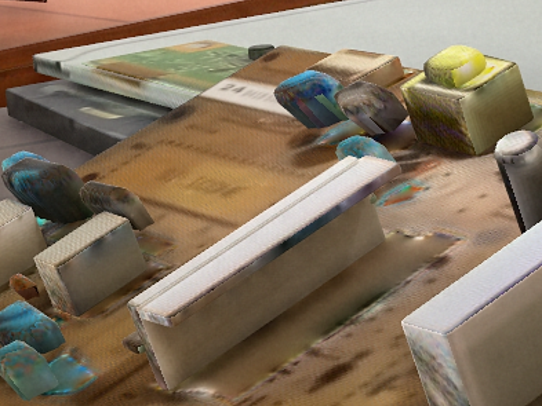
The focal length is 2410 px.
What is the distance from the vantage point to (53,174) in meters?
0.438

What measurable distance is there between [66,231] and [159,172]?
0.075 ft

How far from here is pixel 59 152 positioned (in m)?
0.623

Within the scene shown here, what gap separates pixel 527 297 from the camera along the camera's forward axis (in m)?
0.341

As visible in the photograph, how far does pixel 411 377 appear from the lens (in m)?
0.362

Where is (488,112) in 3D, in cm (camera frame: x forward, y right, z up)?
(42.3, 3.8, 1.6)

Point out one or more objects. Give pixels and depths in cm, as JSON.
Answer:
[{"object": "power supply board", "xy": [141, 307], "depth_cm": 37.6}]

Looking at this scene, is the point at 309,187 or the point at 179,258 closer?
the point at 309,187

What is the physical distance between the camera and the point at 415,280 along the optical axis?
390 millimetres

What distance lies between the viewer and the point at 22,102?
0.659 metres

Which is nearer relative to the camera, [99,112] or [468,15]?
[99,112]

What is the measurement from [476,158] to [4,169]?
0.301ft

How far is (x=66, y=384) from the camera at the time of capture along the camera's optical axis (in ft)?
1.298

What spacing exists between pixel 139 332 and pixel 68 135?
9.95 inches

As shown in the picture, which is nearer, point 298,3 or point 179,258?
point 179,258

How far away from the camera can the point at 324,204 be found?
15.30 inches

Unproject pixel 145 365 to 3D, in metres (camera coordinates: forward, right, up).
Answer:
(0.393, -0.020, -0.027)
